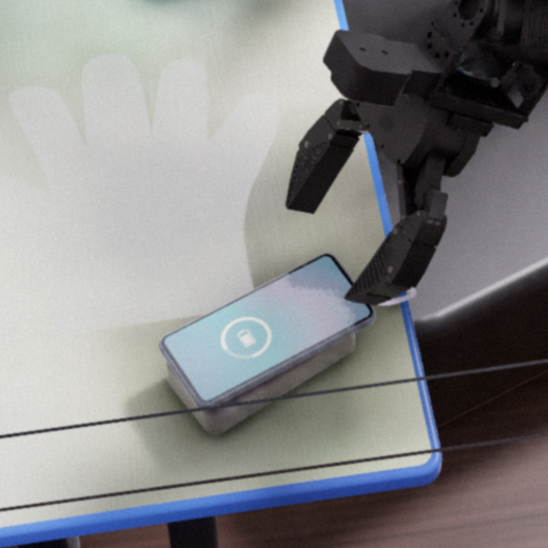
Question: distance from camera to the spot at (241, 361) in feet? Number only.
Answer: 5.4

Question: Find the distance between the phone seen at (235, 353) and the camera. Give it in feet. Number only.
Answer: 5.4

Question: Please report the distance between the lens and the spot at (453, 179). Give it in feet. Number only.
Answer: 7.5

Question: What is the depth value of the spot at (95, 8) in feet? Number only.
Answer: 6.2

